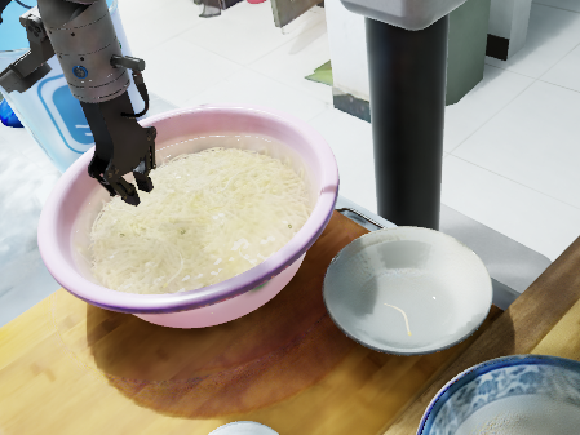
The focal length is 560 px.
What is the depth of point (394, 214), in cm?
110.0
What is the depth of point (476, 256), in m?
0.586
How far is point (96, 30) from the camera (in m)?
0.482
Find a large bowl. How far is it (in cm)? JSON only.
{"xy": [447, 274], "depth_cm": 61.2}
